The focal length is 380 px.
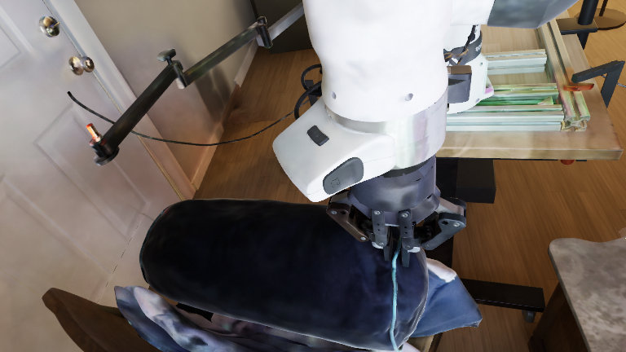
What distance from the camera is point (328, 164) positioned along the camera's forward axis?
0.812 feet

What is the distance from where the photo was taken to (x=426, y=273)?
44.1 centimetres

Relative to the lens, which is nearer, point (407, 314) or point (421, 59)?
point (421, 59)

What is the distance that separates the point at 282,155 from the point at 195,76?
567mm

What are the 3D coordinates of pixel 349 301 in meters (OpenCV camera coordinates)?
(0.040, 0.138, 0.414)

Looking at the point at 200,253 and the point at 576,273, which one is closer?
the point at 200,253

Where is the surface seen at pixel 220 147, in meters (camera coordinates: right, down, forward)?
(-0.554, -0.169, 2.251)

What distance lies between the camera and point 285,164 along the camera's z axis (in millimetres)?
268

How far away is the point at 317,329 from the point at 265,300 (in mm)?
72

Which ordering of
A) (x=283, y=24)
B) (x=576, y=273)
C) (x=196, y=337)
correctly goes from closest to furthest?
(x=196, y=337) → (x=576, y=273) → (x=283, y=24)

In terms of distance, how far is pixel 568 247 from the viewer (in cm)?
81.1

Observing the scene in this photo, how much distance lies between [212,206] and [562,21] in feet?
3.328

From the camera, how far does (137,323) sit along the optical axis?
20.09 inches

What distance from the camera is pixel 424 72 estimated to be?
0.224 metres

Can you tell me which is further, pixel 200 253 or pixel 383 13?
pixel 200 253

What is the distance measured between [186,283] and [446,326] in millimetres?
433

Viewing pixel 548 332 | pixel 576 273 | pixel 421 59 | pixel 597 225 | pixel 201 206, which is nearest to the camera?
pixel 421 59

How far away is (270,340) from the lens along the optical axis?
0.605m

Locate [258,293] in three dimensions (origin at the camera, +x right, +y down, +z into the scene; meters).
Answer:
(-0.067, 0.145, 0.463)

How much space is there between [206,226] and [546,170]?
1627mm

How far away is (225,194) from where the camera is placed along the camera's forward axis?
1.954 meters

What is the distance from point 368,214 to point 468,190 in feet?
3.901

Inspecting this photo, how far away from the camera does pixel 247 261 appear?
1.551 ft
